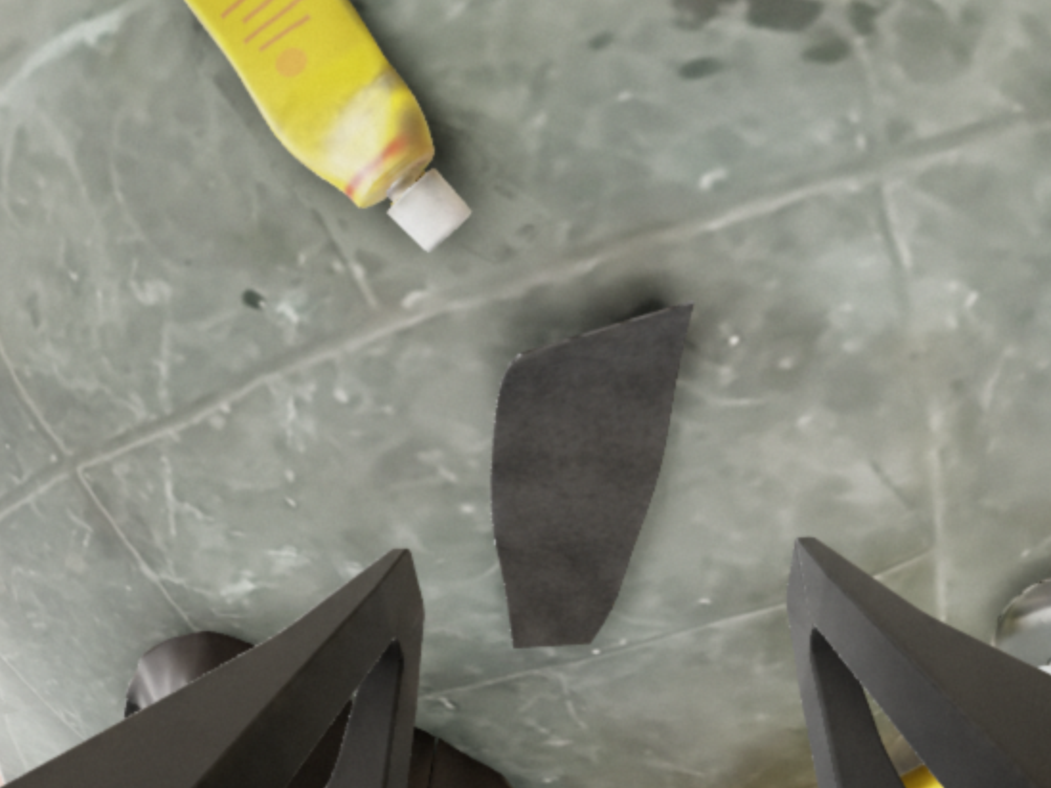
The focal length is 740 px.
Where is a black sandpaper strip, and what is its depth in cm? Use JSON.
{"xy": [552, 408], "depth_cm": 16.7}
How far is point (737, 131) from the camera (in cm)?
14.0
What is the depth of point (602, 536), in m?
0.18
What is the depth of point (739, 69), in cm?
13.4
